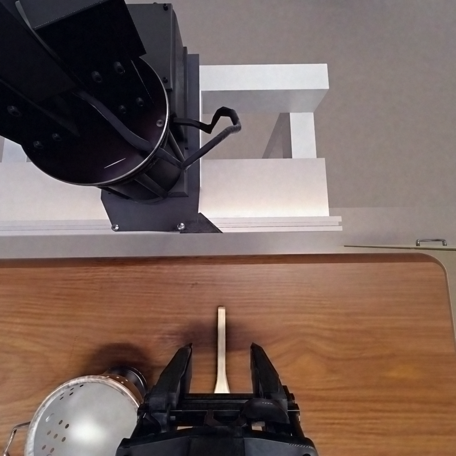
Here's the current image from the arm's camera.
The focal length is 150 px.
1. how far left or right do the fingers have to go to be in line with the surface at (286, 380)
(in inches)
3 in right
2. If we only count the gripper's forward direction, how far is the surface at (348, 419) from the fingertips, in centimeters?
2 cm
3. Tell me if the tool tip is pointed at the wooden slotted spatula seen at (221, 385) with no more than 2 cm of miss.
Nope
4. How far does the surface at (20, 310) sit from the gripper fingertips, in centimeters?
22 cm
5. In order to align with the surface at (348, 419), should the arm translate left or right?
Right
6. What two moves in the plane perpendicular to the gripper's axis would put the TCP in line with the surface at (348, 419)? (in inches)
5 in right, then 3 in down
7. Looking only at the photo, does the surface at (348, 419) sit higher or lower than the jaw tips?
Lower
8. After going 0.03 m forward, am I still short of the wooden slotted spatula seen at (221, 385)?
Nope
